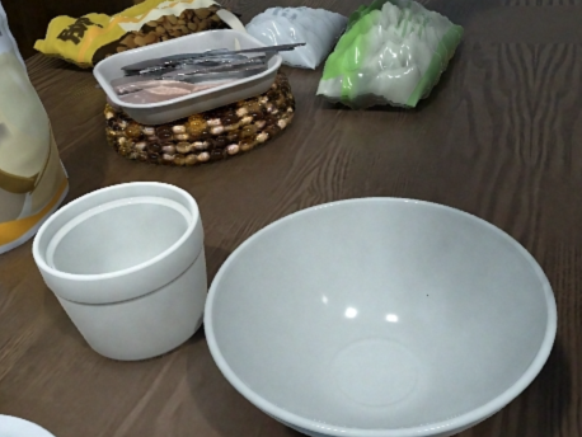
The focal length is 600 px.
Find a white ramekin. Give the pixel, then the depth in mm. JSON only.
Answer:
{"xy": [140, 261], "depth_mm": 366}

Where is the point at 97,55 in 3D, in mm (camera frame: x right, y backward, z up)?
(-215, -677, 181)

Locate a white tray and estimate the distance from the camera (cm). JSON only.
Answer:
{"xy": [238, 66], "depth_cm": 54.7}

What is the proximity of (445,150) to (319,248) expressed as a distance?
7.79 inches

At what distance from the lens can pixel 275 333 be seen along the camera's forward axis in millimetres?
288

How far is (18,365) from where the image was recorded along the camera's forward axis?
12.87 inches

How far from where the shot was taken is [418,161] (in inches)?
18.01

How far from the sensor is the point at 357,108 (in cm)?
54.0

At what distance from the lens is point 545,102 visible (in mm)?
515

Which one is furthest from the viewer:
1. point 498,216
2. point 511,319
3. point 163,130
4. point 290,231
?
point 163,130

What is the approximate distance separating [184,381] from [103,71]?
355mm

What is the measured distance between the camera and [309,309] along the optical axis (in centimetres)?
30.6

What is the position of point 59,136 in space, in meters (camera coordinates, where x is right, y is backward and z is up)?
(-0.216, -0.566, 0.076)

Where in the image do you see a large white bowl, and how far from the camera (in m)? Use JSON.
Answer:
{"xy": [403, 353], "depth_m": 0.293}

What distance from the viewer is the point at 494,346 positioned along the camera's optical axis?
0.26 meters

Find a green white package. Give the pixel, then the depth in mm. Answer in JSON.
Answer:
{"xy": [400, 37], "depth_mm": 542}

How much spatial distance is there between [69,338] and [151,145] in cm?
19.7

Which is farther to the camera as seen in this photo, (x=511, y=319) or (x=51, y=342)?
(x=51, y=342)

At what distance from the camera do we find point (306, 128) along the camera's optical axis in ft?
1.72

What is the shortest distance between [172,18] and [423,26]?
0.32 metres

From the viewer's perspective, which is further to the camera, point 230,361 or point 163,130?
point 163,130
